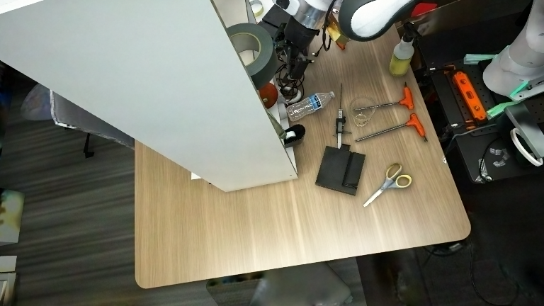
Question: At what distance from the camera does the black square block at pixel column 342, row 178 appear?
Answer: ~1084 mm

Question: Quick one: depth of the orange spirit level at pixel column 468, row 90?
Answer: ~1045 mm

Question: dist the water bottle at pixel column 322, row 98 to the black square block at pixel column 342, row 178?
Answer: ~323 mm

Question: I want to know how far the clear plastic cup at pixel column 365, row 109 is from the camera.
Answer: ~1140 mm

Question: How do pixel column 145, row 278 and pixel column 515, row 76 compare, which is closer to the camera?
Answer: pixel column 515, row 76

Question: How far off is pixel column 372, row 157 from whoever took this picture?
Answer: ~1110 mm

